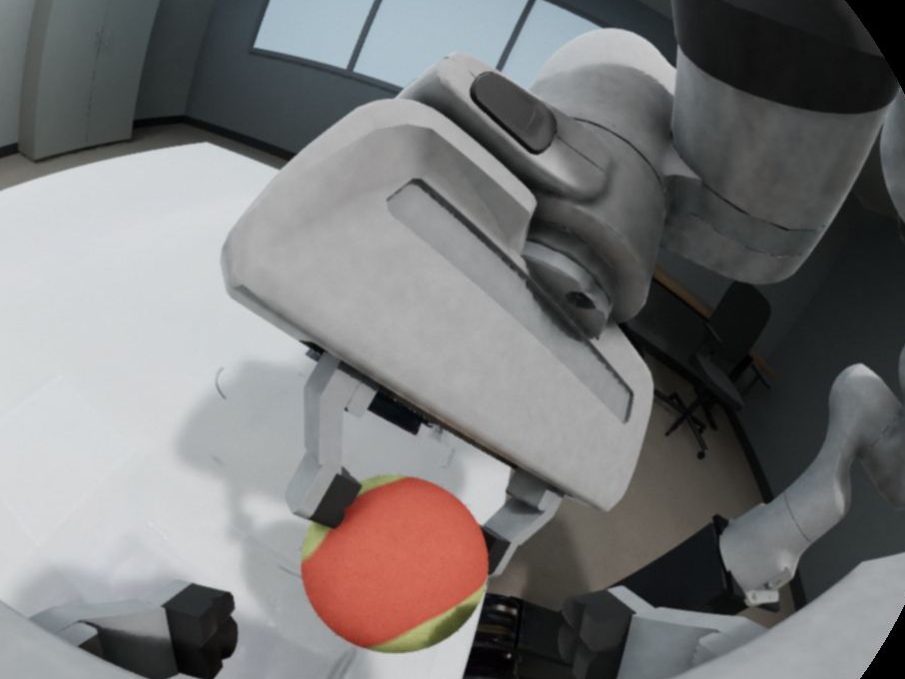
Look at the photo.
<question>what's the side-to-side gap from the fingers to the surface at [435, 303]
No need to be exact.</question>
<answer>Right 0.01 meters.</answer>
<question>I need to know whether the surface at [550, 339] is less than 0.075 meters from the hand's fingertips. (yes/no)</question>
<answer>No.</answer>
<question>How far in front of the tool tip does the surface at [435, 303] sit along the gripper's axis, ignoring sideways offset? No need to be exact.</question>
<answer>0.02 meters.</answer>
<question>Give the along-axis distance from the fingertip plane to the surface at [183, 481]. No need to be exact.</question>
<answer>0.15 meters.</answer>
